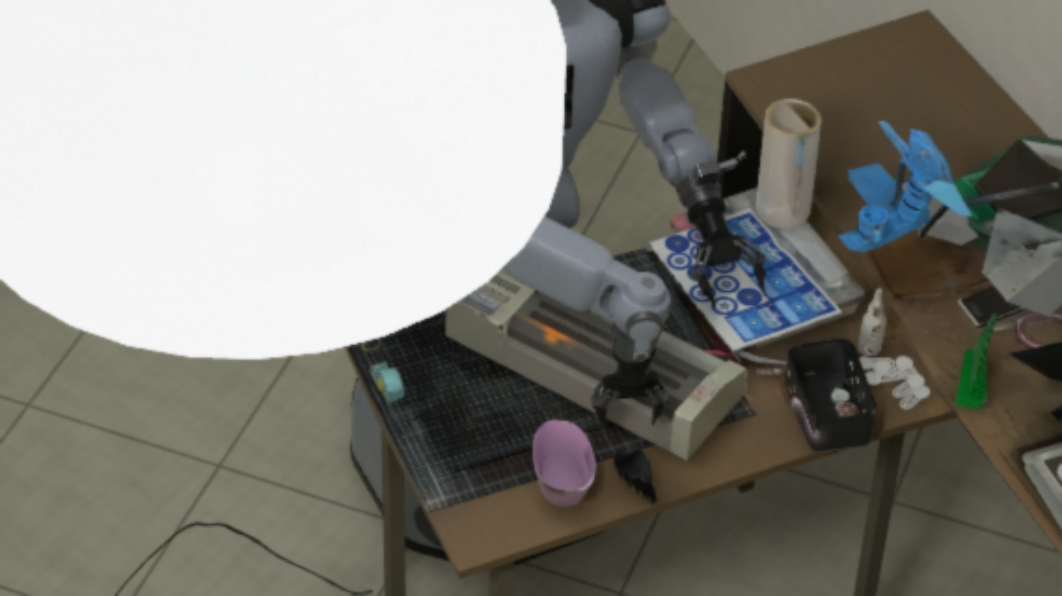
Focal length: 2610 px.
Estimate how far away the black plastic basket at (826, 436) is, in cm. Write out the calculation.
Actual size ≈ 19.8 cm
Edges: (813, 342), (848, 448)
Apparent size = √((848 - 813)² + (448 - 342)²) = 112 px
Depth = focal length × actual size / apparent size = 2610 × 19.8 / 112 = 461.4 cm
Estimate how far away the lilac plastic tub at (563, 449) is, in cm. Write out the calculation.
Actual size ≈ 14.9 cm
Edges: (564, 420), (564, 506)
Apparent size = 506 - 420 = 86 px
Depth = focal length × actual size / apparent size = 2610 × 14.9 / 86 = 452.2 cm
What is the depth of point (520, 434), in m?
4.397
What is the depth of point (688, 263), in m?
4.648
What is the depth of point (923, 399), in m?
4.526
